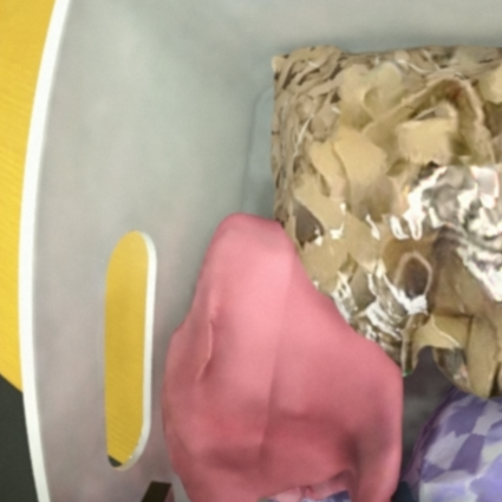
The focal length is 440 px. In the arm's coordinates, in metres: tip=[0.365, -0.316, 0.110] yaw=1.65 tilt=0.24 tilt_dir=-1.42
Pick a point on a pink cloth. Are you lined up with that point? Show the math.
Pink cloth: pixel (287, 388)
Spot straight below the gripper: (290, 470)
Gap right in the picture ≈ -0.002 m
Gap up in the picture ≈ 0.034 m
Picture right, in the arm's axes = (cos(yaw), sin(yaw)) = (cos(1.65), sin(1.65)) = (-0.079, 0.997)
Picture up, in the arm's axes = (-sin(yaw), cos(yaw)) = (-0.997, -0.079)
Move = gap right * picture right + gap up * picture up = -0.002 * (-0.079, 0.997) + 0.034 * (-0.997, -0.079) = (-0.034, -0.005) m
New position = tip + move = (0.365, -0.316) + (-0.034, -0.005) = (0.331, -0.321) m
Length of the move = sqrt((-0.034)^2 + (-0.005)^2) = 0.034 m
Lined up (within 0.02 m)? 0.034 >= 0.02, so no
